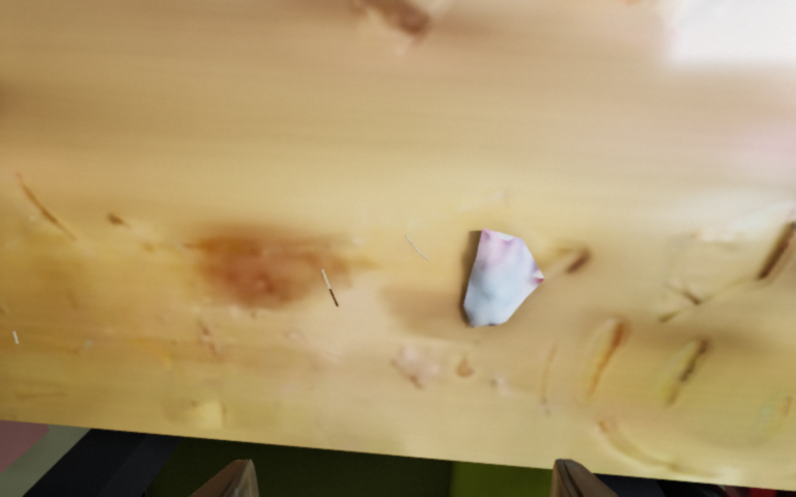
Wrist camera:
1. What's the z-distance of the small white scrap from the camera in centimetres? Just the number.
23.4
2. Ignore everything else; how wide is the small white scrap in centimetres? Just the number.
2.7
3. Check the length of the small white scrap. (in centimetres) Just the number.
3.9
